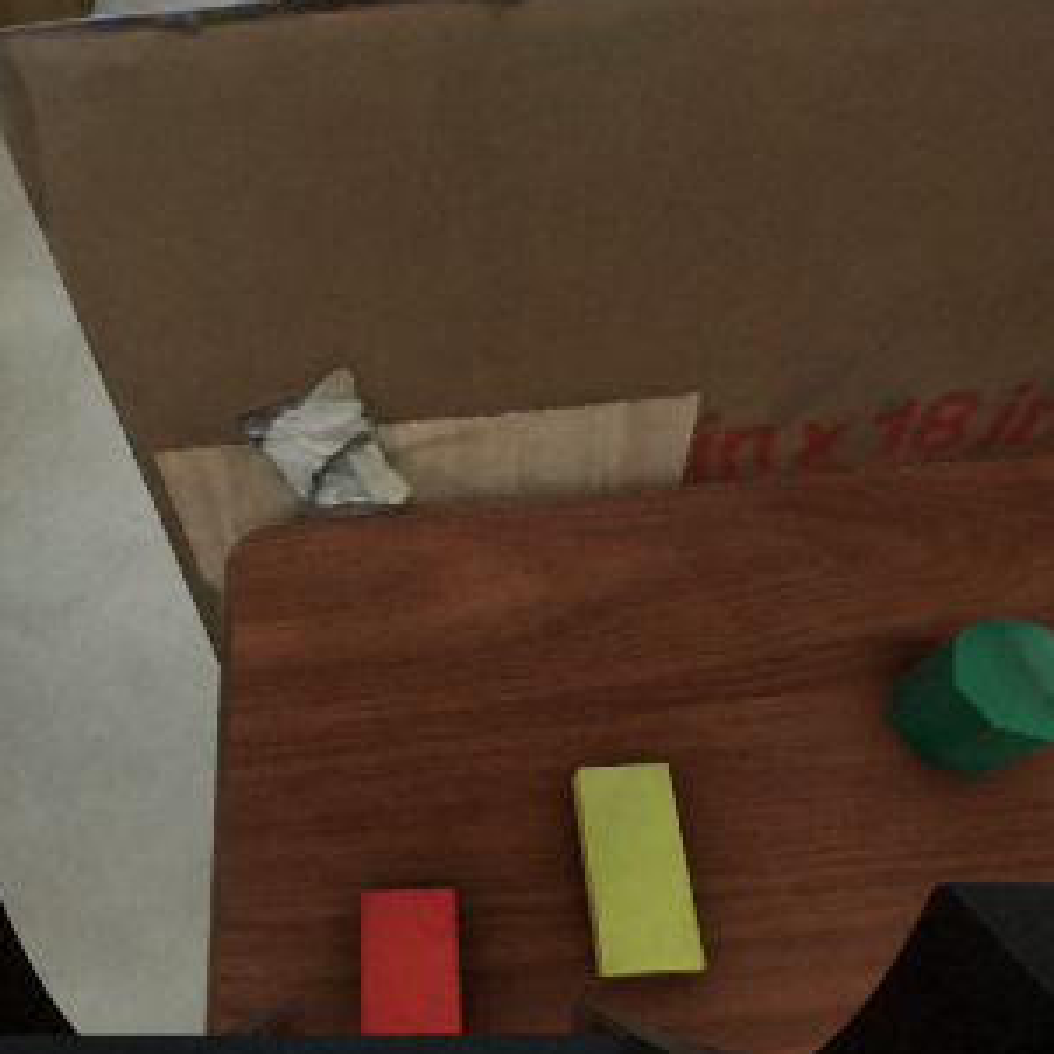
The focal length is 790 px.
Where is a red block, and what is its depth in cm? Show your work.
Pixel: (407, 992)
Opposite edges: (360, 961), (457, 961)
Size in the image = 457 − 360 = 97 px
Actual size ≈ 2.8 cm
Depth = focal length × actual size ÷ size in the image = 790 × 2.8 ÷ 97 = 22.8 cm
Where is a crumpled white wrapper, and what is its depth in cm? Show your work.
Pixel: (337, 421)
Opposite edges: (295, 396), (361, 503)
Size in the image = √((361 − 295)² + (503 − 396)²) = 126 px
Actual size ≈ 4.9 cm
Depth = focal length × actual size ÷ size in the image = 790 × 4.9 ÷ 126 = 30.7 cm
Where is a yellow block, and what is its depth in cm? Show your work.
Pixel: (625, 891)
Opposite edges: (622, 767), (651, 972)
Size in the image = √((651 − 622)² + (972 − 767)²) = 207 px
Actual size ≈ 5.9 cm
Depth = focal length × actual size ÷ size in the image = 790 × 5.9 ÷ 207 = 22.5 cm
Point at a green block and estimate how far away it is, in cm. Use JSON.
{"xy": [982, 695], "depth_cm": 23.3}
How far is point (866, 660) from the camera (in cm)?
28.3
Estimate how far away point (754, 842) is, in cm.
25.6
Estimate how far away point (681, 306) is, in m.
0.281
